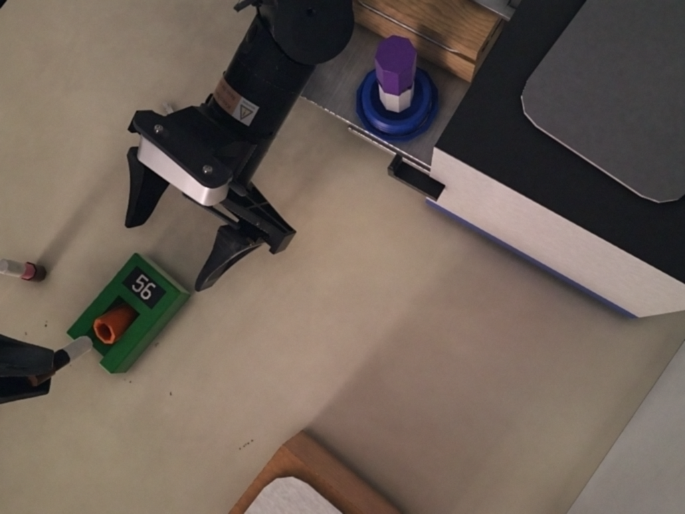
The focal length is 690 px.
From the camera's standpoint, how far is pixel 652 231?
42.9 centimetres

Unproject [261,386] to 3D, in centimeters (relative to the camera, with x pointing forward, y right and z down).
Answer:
(60.8, -7.1, 11.4)

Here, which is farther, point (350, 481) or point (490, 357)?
point (490, 357)

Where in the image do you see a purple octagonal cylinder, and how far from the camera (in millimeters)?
(388,65), 480 millimeters

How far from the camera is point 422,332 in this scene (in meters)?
0.603

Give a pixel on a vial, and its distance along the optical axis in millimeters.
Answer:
(83, 343), 565 millimeters

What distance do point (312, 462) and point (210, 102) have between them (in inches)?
11.00

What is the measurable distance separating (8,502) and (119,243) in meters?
0.248

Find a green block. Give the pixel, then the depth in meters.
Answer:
(114, 327), 0.584 meters

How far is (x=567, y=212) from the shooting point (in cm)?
43.5

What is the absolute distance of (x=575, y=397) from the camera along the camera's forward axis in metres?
0.584

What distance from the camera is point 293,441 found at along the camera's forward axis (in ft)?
1.743

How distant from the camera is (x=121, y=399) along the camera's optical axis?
617 mm

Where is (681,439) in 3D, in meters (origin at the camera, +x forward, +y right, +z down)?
(0.467, 0.229, 0.123)

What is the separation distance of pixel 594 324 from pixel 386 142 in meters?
0.235

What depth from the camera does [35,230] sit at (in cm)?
64.6

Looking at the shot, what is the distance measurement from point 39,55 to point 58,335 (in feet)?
0.893

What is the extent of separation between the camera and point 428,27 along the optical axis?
524 mm

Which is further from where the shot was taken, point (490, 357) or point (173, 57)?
point (173, 57)

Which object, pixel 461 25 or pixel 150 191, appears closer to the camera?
pixel 461 25
